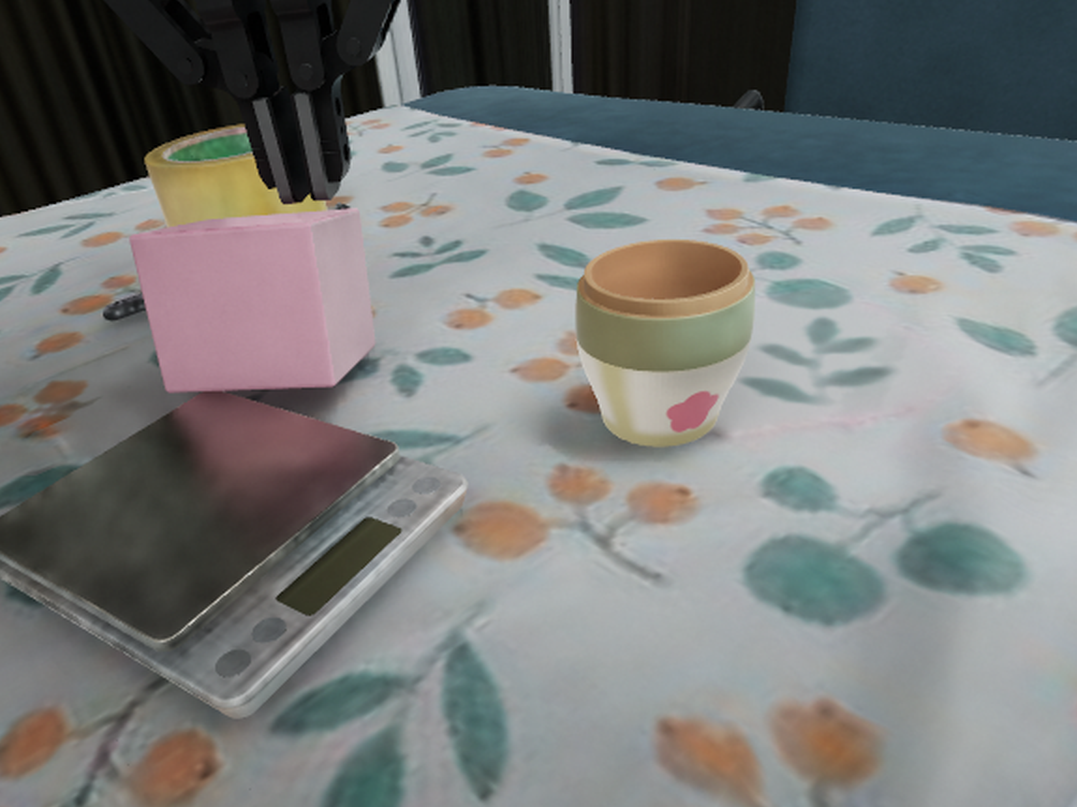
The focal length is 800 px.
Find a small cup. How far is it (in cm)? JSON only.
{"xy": [654, 324], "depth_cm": 23.8}
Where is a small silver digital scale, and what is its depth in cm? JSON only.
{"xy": [221, 583], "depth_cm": 21.8}
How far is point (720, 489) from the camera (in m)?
0.252
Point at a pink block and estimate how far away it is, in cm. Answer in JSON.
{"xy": [246, 304], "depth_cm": 29.2}
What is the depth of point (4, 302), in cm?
46.5
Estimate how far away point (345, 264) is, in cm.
31.7
